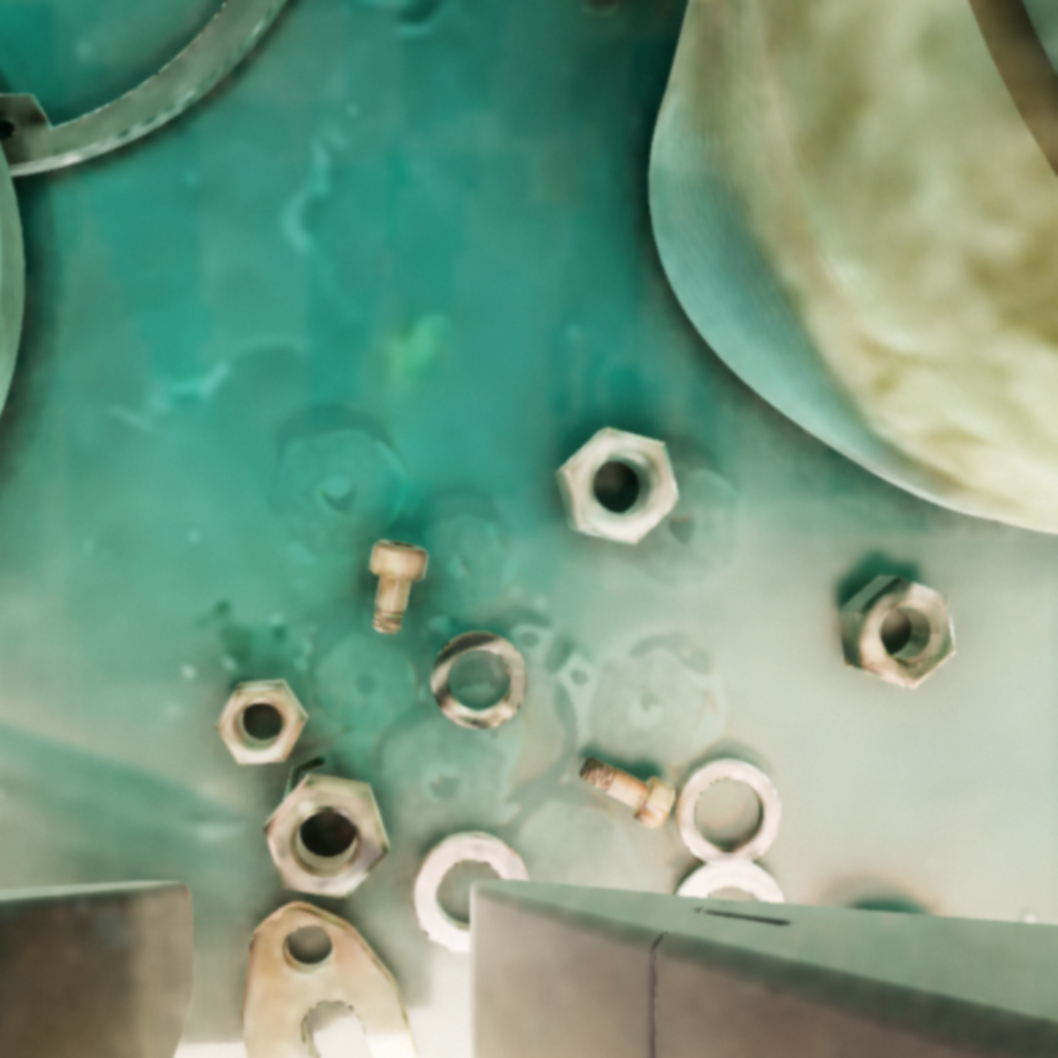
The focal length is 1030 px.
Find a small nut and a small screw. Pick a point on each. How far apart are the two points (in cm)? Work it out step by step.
Small nut: at (294, 723), depth ≈ 11.5 cm
Small screw: at (389, 611), depth ≈ 11.6 cm
Offset in the image plane ≈ 1.6 cm
Depth offset = 11.6 − 11.5 = 0.1 cm
Distance = √(offset in the image plane² + depth offset²) = √(1.6² + 0.1²) = 1.6 cm
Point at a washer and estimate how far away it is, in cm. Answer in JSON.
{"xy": [456, 930], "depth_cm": 11.9}
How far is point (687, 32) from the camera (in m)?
0.100
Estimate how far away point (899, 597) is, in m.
0.119
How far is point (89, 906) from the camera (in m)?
0.062
